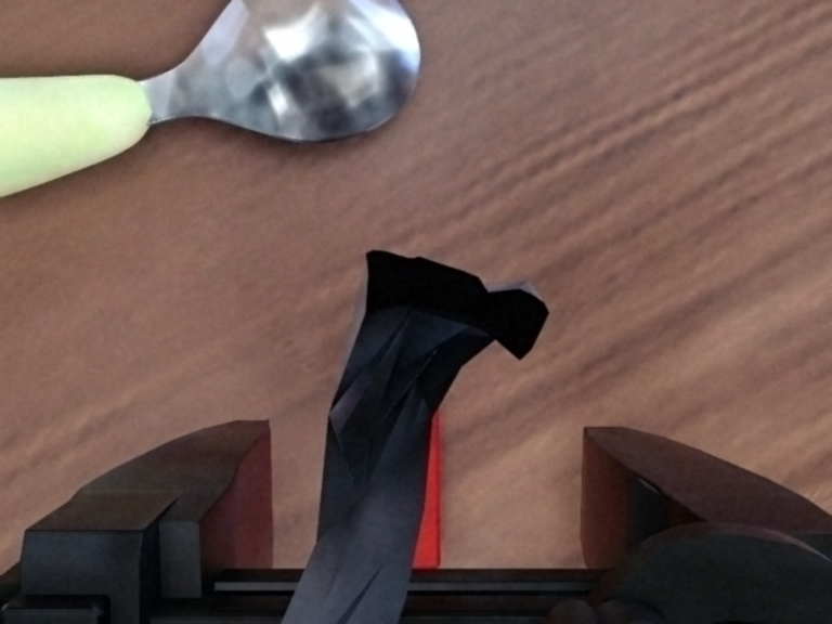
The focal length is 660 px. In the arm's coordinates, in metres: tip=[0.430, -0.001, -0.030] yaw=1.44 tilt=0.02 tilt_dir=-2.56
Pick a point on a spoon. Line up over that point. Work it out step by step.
Spoon: pixel (361, 55)
Where the gripper would land: (428, 465)
Error right in the image ≈ -0.013 m
Error up in the image ≈ 0.081 m
Image right, in the arm's axes = (cos(yaw), sin(yaw)) = (cos(1.44), sin(1.44)) = (0.130, 0.991)
Image up, in the arm's axes = (-sin(yaw), cos(yaw)) = (-0.991, 0.130)
Move = error right × image right + error up × image up = -0.013 × (0.130, 0.991) + 0.081 × (-0.991, 0.130) = (-0.082, -0.002) m
New position = tip + move = (0.430, -0.001) + (-0.082, -0.002) = (0.348, -0.003) m
Distance to move = √((-0.082)² + (-0.002)²) = 0.082 m
Lined up before the move (within 0.02 m)? 0.082 ≥ 0.02, so no
